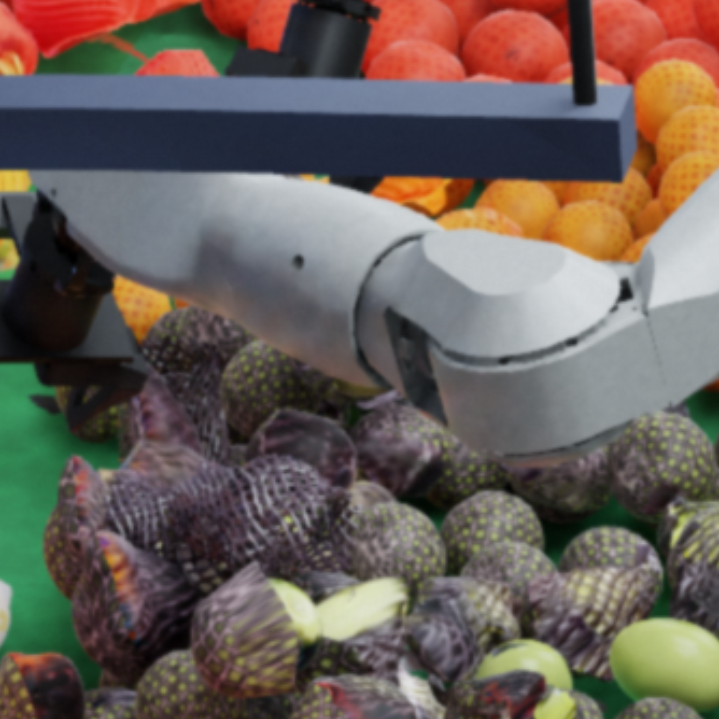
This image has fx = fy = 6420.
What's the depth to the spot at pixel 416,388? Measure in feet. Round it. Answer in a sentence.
From the lens, the spot at pixel 416,388 is about 12 ft away.
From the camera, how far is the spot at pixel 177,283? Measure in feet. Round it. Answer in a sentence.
The estimated depth of the spot at pixel 177,283 from the camera is 12 ft.
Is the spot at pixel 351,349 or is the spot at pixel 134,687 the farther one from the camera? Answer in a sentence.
Of the spot at pixel 351,349 and the spot at pixel 134,687, the one with the larger depth is the spot at pixel 134,687.
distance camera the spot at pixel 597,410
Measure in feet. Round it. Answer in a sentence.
The spot at pixel 597,410 lies at roughly 12 ft from the camera.
